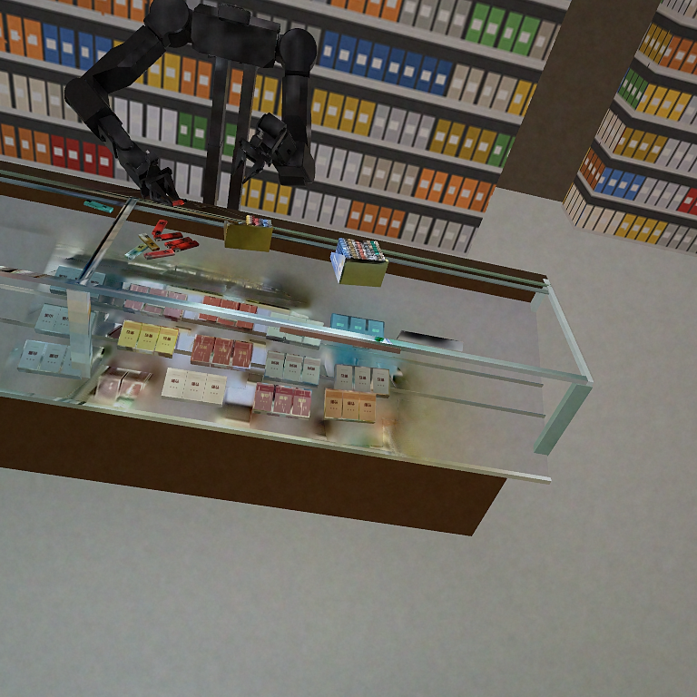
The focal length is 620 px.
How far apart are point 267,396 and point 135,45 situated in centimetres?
114.3

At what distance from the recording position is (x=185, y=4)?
74.59 inches

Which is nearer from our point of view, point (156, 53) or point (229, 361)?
point (229, 361)

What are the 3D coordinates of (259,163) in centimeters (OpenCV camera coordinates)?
(-24.9, -51.5, 173.1)

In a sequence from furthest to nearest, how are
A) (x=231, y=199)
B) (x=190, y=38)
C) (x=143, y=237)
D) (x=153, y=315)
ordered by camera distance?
(x=231, y=199), (x=190, y=38), (x=153, y=315), (x=143, y=237)

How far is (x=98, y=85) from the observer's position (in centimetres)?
191.2

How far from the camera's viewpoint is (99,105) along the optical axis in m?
1.82

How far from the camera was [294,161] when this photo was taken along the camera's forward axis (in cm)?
194.2

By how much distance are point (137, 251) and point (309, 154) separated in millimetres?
673

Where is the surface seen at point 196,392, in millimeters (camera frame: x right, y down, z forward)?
(-425, 123, 1736)

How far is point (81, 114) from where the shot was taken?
1.83m

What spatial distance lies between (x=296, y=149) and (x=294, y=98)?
0.18m

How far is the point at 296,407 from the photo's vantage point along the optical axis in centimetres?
177.7

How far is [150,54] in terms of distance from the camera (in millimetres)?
1914

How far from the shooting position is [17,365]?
1667 mm

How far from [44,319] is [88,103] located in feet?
2.15

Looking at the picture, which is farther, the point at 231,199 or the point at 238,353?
the point at 231,199
